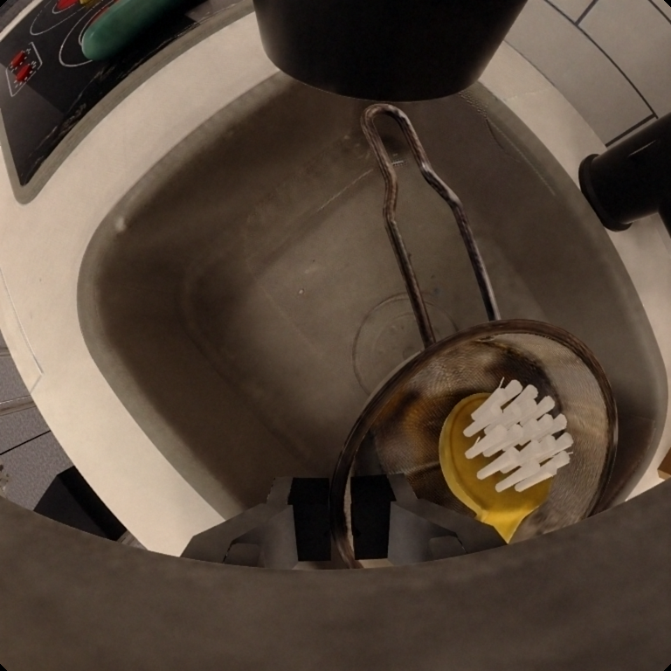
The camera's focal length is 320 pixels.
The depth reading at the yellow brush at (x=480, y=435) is 0.086 meters.
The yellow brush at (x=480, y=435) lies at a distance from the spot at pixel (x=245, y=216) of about 0.145 meters.
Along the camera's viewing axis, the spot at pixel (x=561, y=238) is 0.111 meters out.
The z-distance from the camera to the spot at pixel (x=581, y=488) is 0.084 meters.
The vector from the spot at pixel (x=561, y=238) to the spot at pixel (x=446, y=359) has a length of 0.079 meters.
